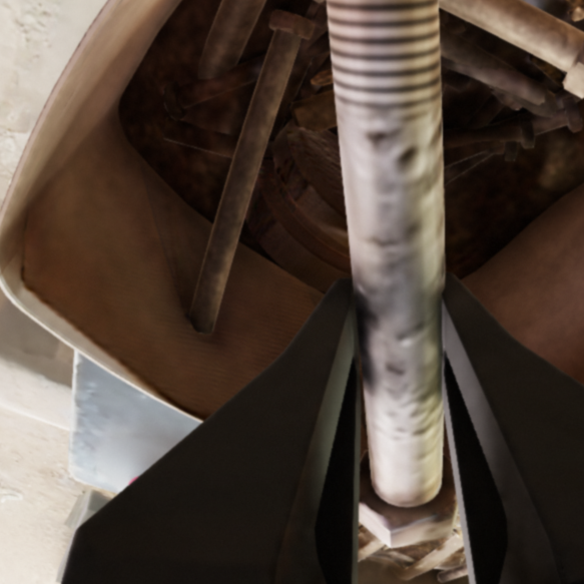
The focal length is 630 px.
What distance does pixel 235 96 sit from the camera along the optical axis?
169 mm

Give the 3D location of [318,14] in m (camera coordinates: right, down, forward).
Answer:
(0.005, -0.069, 0.147)

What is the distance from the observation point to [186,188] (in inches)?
7.50

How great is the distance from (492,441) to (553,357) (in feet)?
0.336

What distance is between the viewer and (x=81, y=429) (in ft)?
1.162

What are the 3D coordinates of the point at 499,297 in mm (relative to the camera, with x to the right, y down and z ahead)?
(64, 2, 188)

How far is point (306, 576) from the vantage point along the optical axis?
5.9cm

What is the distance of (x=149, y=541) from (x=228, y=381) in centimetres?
11.6

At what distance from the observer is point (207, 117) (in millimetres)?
172

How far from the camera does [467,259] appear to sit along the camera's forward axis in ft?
0.657

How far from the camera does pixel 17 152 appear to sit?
1318 millimetres

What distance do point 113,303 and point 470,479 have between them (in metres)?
0.097

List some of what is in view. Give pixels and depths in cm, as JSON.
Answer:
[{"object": "long rusty bolt", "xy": [405, 226], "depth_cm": 9.2}]

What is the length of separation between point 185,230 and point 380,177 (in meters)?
0.110

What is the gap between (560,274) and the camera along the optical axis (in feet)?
0.561
